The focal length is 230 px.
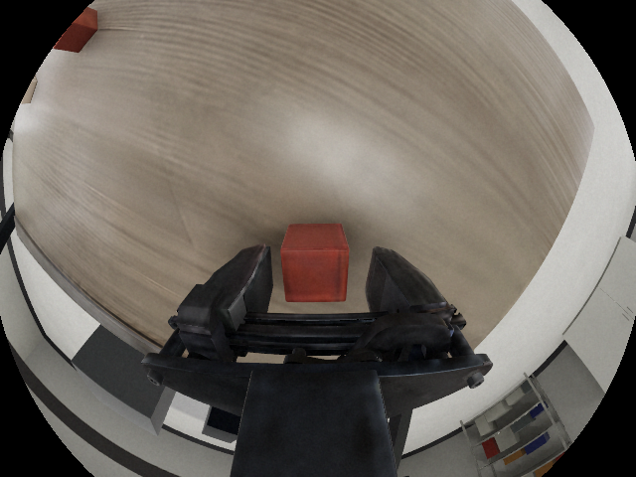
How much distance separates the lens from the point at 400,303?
0.061 meters

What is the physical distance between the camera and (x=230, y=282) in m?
0.072

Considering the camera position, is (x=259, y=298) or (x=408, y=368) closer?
(x=408, y=368)

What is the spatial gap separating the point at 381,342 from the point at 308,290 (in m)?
0.055

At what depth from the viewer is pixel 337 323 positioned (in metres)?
0.068

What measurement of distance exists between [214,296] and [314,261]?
0.149 ft

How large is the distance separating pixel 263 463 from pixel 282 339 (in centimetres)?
3.9

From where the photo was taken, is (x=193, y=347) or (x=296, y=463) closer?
(x=296, y=463)

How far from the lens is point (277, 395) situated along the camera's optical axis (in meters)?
0.036

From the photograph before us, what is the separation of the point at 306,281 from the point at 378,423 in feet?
0.236

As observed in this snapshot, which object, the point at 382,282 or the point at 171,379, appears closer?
the point at 171,379

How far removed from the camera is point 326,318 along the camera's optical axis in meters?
0.069

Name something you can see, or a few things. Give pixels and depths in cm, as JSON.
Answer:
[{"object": "red cube", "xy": [315, 243], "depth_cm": 9.6}]

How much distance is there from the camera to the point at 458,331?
0.058m

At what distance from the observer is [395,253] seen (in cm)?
9.0

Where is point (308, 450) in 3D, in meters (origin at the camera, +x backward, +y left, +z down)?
(-0.026, 0.002, 0.035)

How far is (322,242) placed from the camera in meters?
0.097

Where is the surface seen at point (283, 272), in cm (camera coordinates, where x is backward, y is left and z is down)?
(-9.7, 1.5, 1.5)
